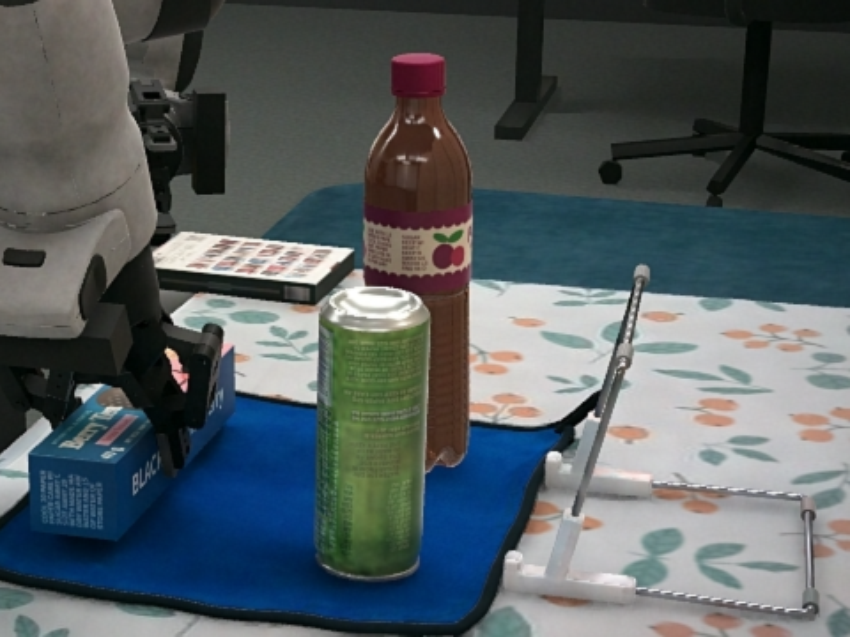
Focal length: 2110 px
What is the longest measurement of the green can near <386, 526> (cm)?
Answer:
15.3
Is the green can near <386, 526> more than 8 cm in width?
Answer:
Nope
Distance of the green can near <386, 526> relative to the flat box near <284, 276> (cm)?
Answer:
50.8
